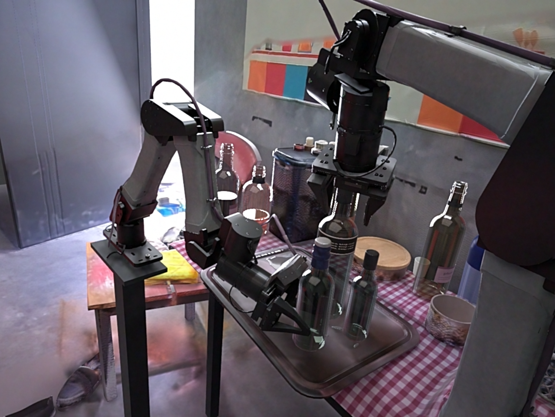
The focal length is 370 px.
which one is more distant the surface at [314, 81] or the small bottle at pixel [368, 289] The small bottle at pixel [368, 289]
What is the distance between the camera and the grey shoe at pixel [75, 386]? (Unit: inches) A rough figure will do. 51 inches
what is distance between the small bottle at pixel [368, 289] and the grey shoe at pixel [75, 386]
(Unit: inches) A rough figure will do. 46 inches
